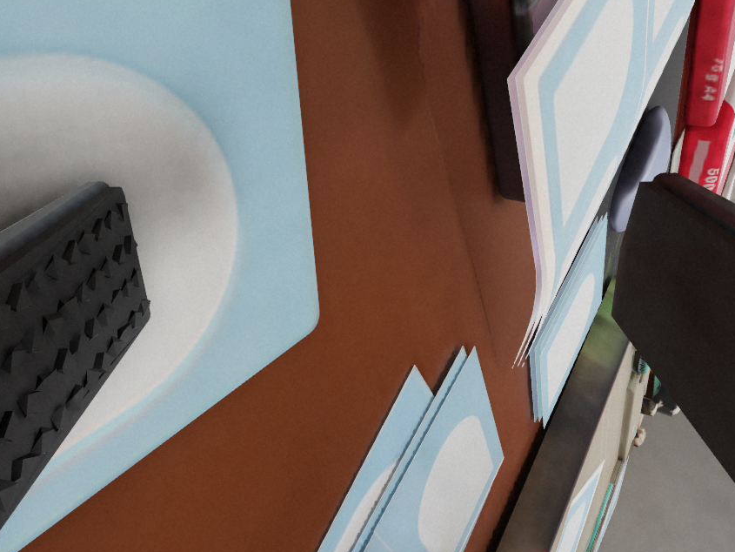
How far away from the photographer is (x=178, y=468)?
13.5 cm

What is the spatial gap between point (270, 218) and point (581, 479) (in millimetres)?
409

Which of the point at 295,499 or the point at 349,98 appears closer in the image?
the point at 349,98

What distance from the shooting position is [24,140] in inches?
3.37

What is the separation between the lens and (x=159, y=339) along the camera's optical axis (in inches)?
4.60

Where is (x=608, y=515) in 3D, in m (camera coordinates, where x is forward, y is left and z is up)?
(1.256, -0.547, -0.544)

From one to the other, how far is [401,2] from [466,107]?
0.060 m

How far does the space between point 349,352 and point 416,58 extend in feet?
0.326

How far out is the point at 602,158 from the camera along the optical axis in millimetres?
274

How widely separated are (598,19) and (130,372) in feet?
0.698

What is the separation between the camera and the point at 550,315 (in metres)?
0.386

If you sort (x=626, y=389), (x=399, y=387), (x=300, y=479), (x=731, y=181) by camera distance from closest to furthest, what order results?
(x=300, y=479) < (x=399, y=387) < (x=626, y=389) < (x=731, y=181)

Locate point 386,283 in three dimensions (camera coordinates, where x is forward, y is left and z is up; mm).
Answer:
(196, -7, -3)

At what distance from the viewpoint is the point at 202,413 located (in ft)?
0.436

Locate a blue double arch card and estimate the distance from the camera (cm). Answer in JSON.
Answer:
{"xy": [453, 490], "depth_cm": 30.0}

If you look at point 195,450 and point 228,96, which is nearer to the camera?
point 228,96

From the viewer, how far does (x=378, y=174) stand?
0.175 meters

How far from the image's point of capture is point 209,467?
0.472 ft
